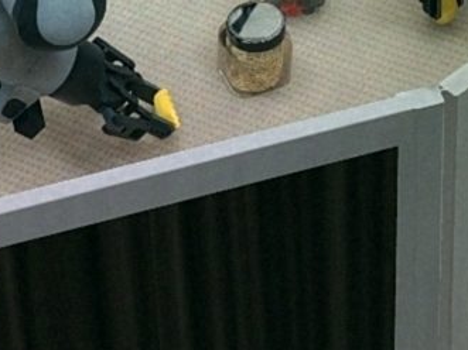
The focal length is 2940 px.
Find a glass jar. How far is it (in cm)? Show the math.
Pixel: (239, 81)
Edge pixels: (216, 59), (292, 59)
Size in pixels = 292 - 216 = 76 px
True size ≈ 9.1 cm
Depth = focal length × true size / size in pixels = 2940 × 9.1 / 76 = 352.0 cm
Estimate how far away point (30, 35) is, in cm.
309.6
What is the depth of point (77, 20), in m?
3.08
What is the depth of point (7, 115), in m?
3.28
